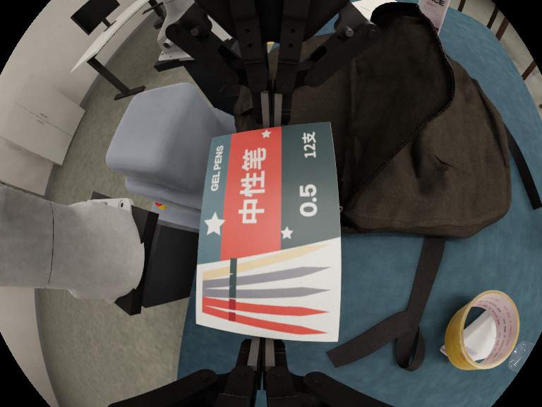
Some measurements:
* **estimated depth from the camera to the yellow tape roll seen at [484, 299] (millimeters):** 130
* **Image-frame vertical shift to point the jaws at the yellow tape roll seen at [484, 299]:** down
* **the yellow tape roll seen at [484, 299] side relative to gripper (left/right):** right
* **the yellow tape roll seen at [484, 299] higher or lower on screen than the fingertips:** higher
